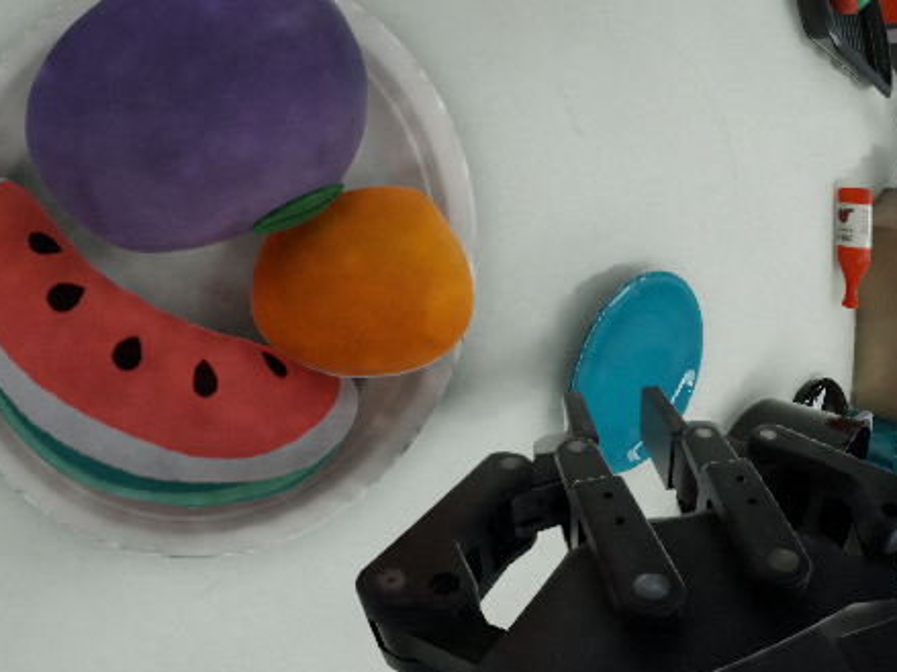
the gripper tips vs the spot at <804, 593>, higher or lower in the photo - Higher
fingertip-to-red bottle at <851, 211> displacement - Right: 25.8 centimeters; up: 8.6 centimeters; forward: 18.9 centimeters
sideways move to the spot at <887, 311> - Right: 35.2 centimeters
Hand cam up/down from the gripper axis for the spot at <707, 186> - Up
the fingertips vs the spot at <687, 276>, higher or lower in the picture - Lower
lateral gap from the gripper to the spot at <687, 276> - Right: 5.7 centimeters
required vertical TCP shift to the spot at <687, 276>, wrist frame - Up: 3.8 centimeters
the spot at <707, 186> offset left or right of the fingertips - Right: 7.1 centimeters
